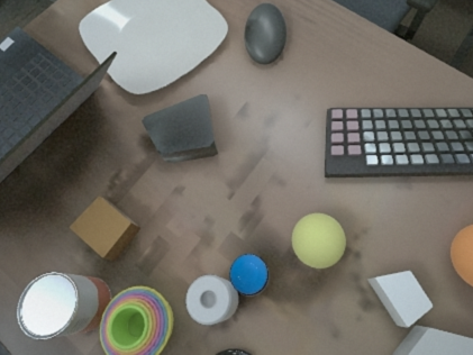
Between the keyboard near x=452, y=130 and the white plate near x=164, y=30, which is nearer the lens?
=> The keyboard
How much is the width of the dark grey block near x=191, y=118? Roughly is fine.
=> 9 cm
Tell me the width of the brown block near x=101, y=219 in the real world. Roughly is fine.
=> 7 cm
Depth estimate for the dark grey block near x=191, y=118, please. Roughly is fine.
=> 54 cm
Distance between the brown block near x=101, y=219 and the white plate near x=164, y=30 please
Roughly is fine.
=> 34 cm
